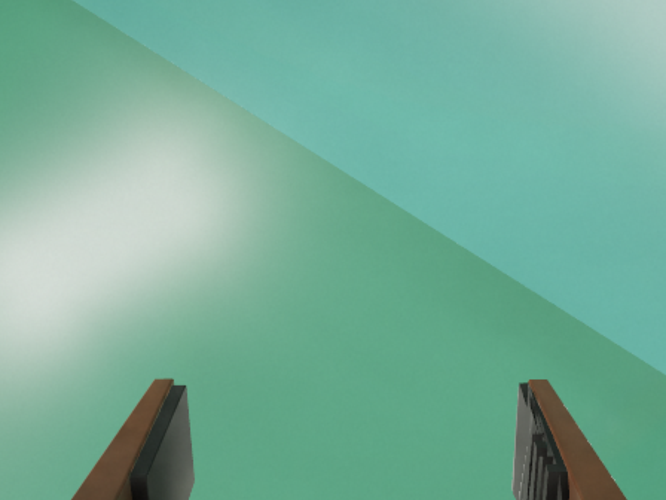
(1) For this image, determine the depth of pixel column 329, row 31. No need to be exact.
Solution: 28 cm.
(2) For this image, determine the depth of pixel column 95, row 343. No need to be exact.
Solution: 38 cm.
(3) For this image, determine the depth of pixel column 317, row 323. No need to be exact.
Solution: 35 cm.
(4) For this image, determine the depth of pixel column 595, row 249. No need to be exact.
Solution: 31 cm.
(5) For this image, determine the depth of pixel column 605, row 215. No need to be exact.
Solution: 30 cm.
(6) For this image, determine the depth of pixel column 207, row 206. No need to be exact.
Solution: 33 cm.
